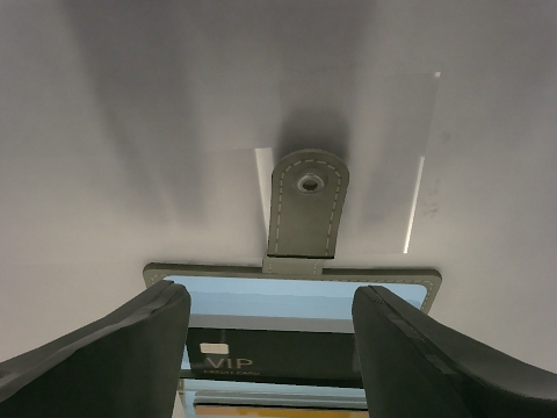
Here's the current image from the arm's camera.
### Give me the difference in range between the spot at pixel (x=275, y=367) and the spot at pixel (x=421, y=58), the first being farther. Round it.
approximately 4 in

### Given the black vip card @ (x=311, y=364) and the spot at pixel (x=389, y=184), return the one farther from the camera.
the black vip card @ (x=311, y=364)

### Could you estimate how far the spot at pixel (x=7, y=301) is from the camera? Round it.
approximately 8 in

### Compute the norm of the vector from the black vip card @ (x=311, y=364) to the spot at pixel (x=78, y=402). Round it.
approximately 6 in

